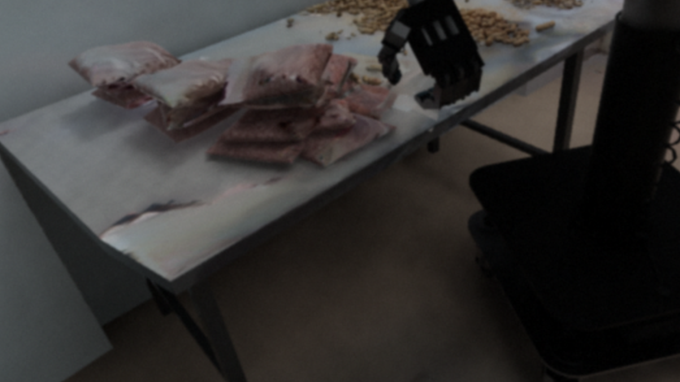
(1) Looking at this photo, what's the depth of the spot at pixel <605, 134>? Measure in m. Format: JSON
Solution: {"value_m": 1.21}
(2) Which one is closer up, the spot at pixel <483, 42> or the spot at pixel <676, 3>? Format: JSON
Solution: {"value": "spot at pixel <676, 3>"}
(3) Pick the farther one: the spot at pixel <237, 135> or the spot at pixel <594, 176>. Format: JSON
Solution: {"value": "spot at pixel <594, 176>"}
